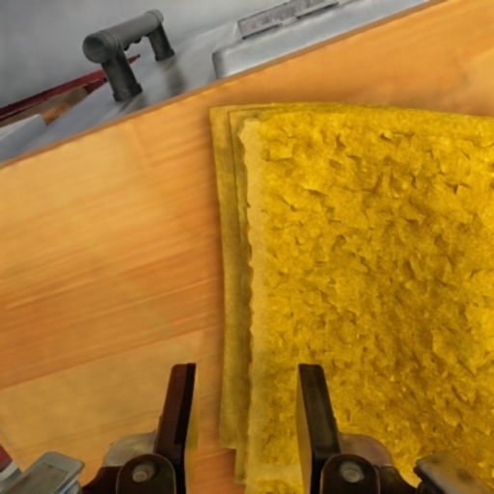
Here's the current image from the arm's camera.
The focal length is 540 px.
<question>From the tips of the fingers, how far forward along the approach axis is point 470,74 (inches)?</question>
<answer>about 1.2 in</answer>
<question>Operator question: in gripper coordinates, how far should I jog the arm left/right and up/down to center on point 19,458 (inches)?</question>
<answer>3.7 in left / 2.6 in down</answer>
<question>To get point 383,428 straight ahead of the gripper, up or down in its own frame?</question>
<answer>down</answer>
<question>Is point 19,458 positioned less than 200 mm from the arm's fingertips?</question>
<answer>yep</answer>
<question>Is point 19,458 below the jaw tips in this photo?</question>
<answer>yep</answer>
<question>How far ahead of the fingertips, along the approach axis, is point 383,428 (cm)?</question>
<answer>about 1.9 cm</answer>
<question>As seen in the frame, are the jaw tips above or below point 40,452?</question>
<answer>above</answer>
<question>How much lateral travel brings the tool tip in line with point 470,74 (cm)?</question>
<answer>6.3 cm right</answer>
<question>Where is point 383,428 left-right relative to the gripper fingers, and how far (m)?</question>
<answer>0.048 m right</answer>
